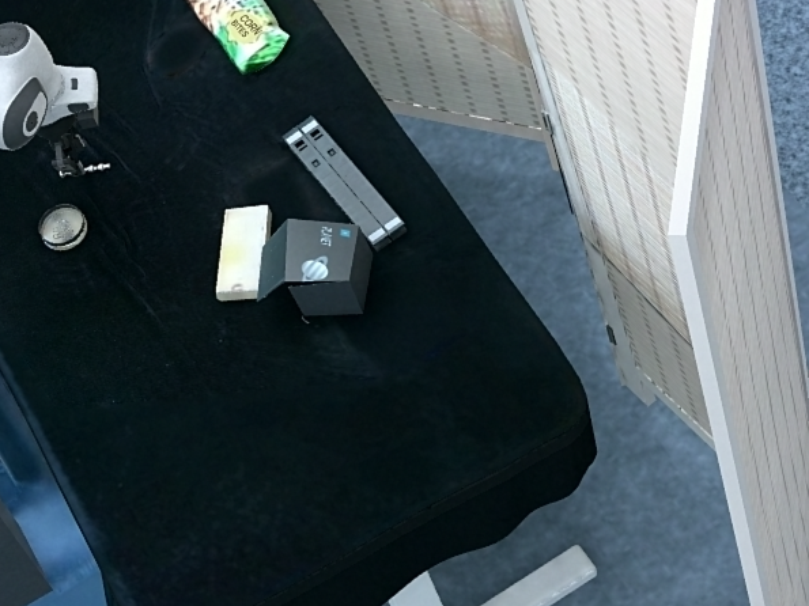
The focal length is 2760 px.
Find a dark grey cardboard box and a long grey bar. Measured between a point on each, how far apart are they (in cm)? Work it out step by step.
Dark grey cardboard box: pixel (339, 288), depth: about 404.8 cm
Long grey bar: pixel (333, 165), depth: about 423.0 cm
Offset in the image plane: about 19.2 cm
Depth offset = 423.0 - 404.8 = 18.2 cm
Total distance = sqrt(offset in the image plane^2 + depth offset^2) = sqrt(19.2^2 + 18.2^2) = 26.5 cm
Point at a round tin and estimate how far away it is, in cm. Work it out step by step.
Location: (72, 214)
Edges: (42, 237), (84, 216)
Size in the image = sqrt((84 - 42)^2 + (237 - 216)^2) = 47 px
Actual size: about 7.4 cm
Depth = focal length * actual size / size in the image = 2760 * 7.4 / 47 = 434.6 cm
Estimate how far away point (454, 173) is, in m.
5.050
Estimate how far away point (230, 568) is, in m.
3.941
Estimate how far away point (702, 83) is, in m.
2.839
